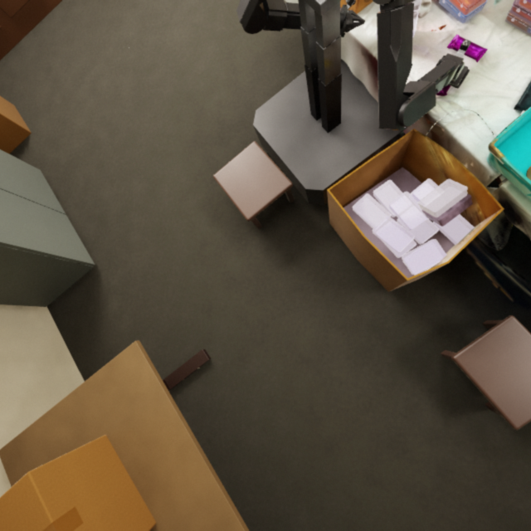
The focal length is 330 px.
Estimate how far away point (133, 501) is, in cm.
112.2
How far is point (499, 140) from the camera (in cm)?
119.4
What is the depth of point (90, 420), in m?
1.26
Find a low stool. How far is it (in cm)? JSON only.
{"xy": [254, 176], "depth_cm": 174.9}
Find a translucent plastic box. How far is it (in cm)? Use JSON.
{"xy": [368, 212], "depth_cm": 156.9}
